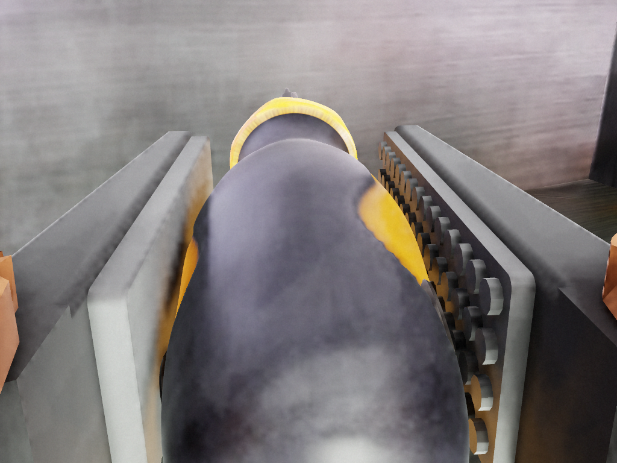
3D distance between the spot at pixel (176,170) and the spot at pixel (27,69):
20.0 cm.
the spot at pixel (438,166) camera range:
8.0 cm.
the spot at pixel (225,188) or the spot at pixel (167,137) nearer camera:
The spot at pixel (225,188).
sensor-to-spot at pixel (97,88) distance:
26.2 cm.
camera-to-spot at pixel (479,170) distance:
7.6 cm.
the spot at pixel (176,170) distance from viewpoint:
8.3 cm.
